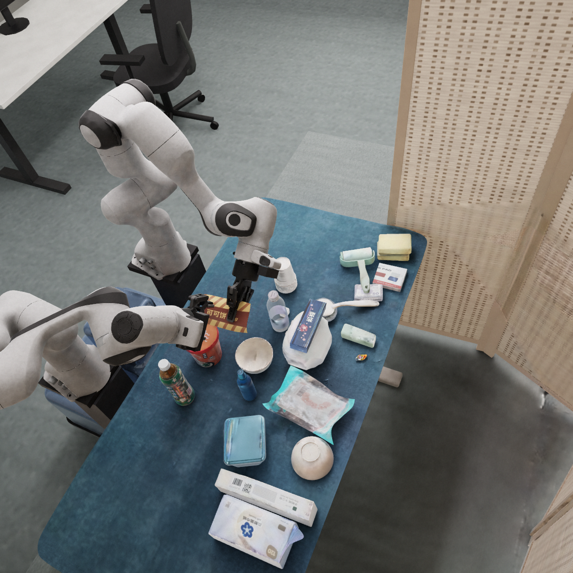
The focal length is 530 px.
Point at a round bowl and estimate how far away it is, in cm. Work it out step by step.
Position in the image: (247, 353)
Edge pixels: (235, 355), (272, 355)
Size in pixels = 272 - 235 = 37 px
Real size: about 11.5 cm
Distance = focal length * real size / size in pixels = 530 * 11.5 / 37 = 164.7 cm
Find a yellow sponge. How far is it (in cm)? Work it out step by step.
Position in the image: (386, 246)
Edge pixels: (378, 244), (411, 243)
Size in pixels = sqrt((411 - 378)^2 + (244 - 243)^2) = 33 px
Real size: about 10.9 cm
Distance = focal length * real size / size in pixels = 530 * 10.9 / 33 = 175.1 cm
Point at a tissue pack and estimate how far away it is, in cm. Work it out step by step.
Position in the image: (244, 527)
Edge pixels: (216, 512), (291, 546)
Size in pixels = sqrt((291 - 216)^2 + (546 - 512)^2) = 82 px
Real size: about 20.0 cm
Distance = focal length * real size / size in pixels = 530 * 20.0 / 82 = 129.3 cm
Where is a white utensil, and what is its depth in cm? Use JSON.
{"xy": [330, 310], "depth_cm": 169.5}
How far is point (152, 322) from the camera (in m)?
1.133
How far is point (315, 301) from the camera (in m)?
1.571
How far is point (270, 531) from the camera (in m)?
1.265
